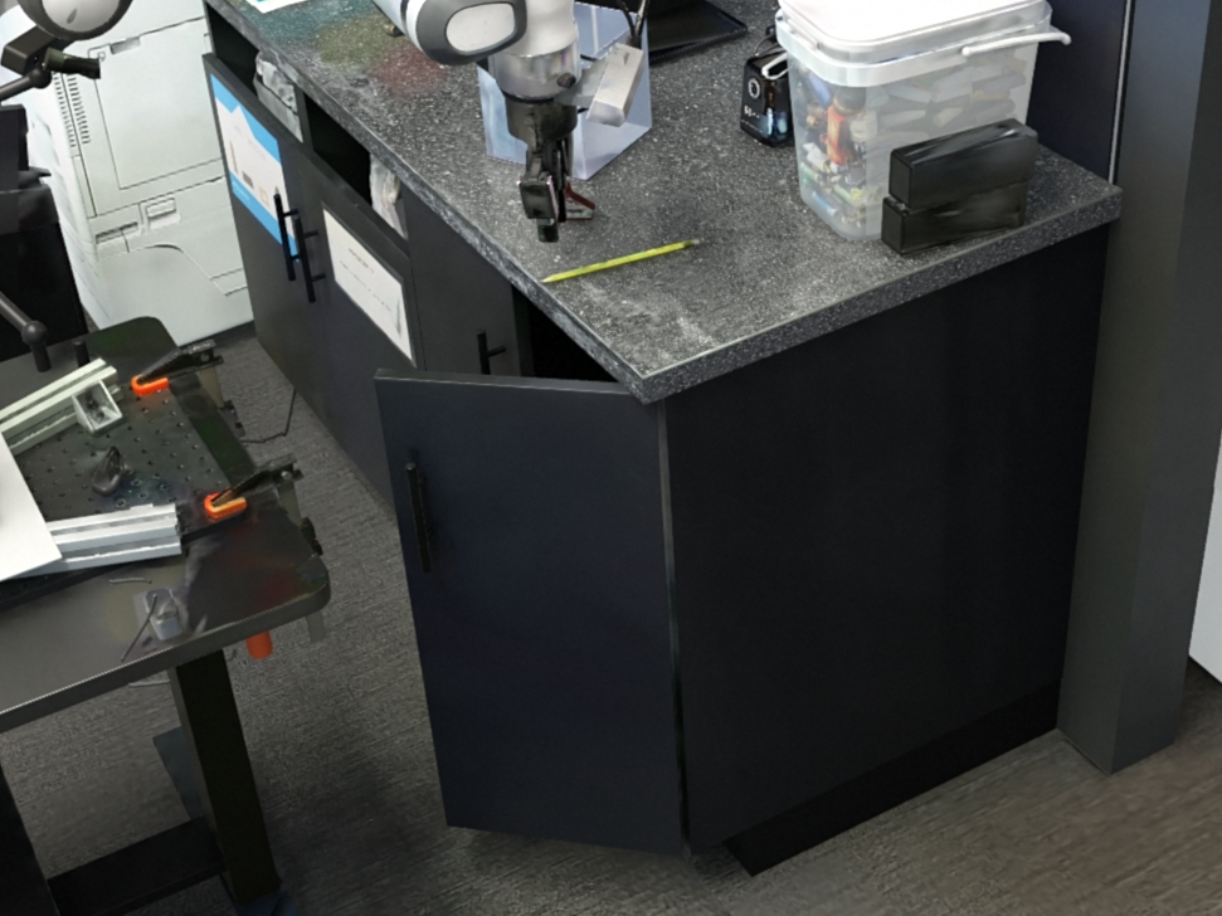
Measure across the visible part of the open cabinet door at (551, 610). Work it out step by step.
Physical size: about 31.6 cm
Opposite edges: (412, 619), (670, 604)
Size in the image = sqrt((670 - 412)^2 + (619 - 604)^2) = 258 px
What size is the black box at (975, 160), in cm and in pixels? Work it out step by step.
Physical size: about 16.0 cm
Opposite edges: (888, 183), (1036, 145)
Size in the image = sqrt((1036 - 888)^2 + (183 - 145)^2) = 153 px
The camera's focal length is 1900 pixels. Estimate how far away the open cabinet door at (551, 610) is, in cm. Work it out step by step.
Depth = focal length * physical size / size in the image = 1900 * 31.6 / 258 = 232.7 cm
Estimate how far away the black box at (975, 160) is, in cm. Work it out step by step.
Depth = focal length * physical size / size in the image = 1900 * 16.0 / 153 = 198.7 cm
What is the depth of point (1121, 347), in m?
2.210
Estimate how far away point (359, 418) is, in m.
3.019
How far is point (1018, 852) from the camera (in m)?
2.457
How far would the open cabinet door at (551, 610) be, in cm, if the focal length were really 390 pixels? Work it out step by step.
Depth = focal length * physical size / size in the image = 390 * 31.6 / 258 = 47.8 cm
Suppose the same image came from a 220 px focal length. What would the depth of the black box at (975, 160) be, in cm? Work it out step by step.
Depth = focal length * physical size / size in the image = 220 * 16.0 / 153 = 23.0 cm
